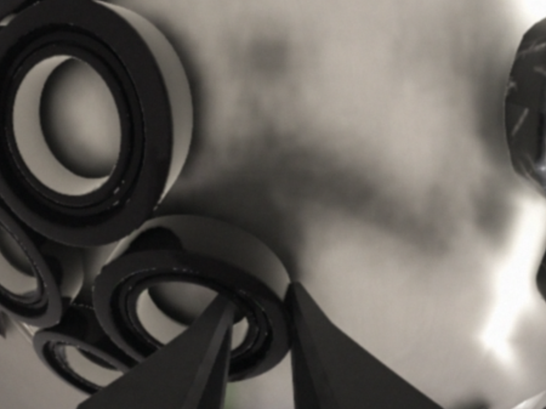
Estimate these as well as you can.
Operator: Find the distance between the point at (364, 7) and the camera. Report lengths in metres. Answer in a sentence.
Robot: That's 0.069 m.
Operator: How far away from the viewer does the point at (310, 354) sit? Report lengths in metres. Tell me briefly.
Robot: Somewhere near 0.067 m.
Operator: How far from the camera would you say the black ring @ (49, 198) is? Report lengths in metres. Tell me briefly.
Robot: Looks like 0.076 m.
